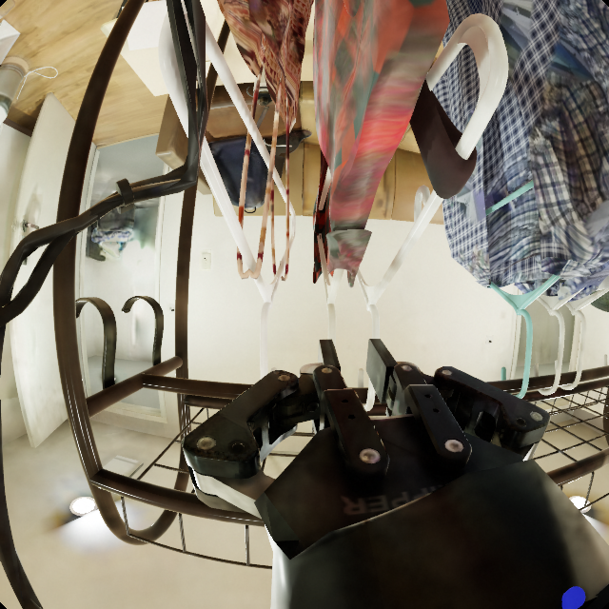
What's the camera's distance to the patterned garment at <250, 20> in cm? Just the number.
18.6
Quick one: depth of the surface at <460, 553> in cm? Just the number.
2.6
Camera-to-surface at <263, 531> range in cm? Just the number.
117.8
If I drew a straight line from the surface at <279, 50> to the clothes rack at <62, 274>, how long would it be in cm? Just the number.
28.2
